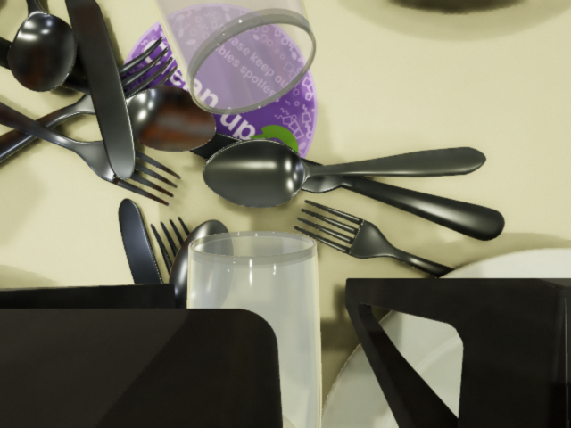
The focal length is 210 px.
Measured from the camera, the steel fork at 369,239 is 142 mm away.
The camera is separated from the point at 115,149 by 115 mm.
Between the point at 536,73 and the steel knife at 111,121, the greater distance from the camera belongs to the point at 536,73.
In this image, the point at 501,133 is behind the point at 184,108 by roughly 32 mm.
